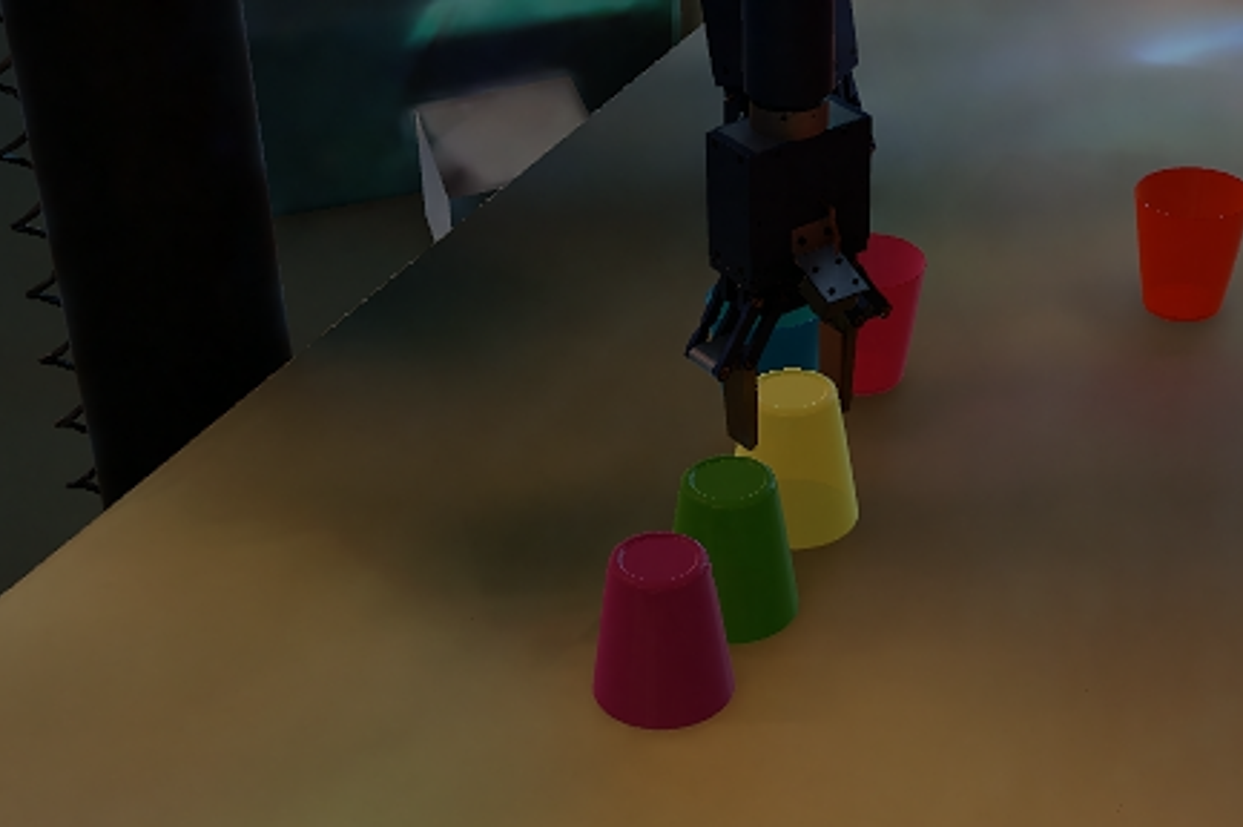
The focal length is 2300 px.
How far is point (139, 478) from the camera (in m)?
1.682
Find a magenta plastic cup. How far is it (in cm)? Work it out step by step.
Pixel: (635, 681)
Opposite edges: (663, 531), (663, 728)
Size in the image = 728 − 531 = 197 px
Physical size ≈ 10.4 cm
Depth = focal length × physical size / size in the image = 2300 × 10.4 / 197 = 121.4 cm
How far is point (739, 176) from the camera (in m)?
1.208
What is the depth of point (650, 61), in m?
3.399
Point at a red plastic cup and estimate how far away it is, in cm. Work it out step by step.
Pixel: (1178, 257)
Opposite edges: (1194, 166), (1194, 320)
Size in the image = 320 − 166 = 154 px
Physical size ≈ 10.6 cm
Depth = focal length × physical size / size in the image = 2300 × 10.6 / 154 = 158.3 cm
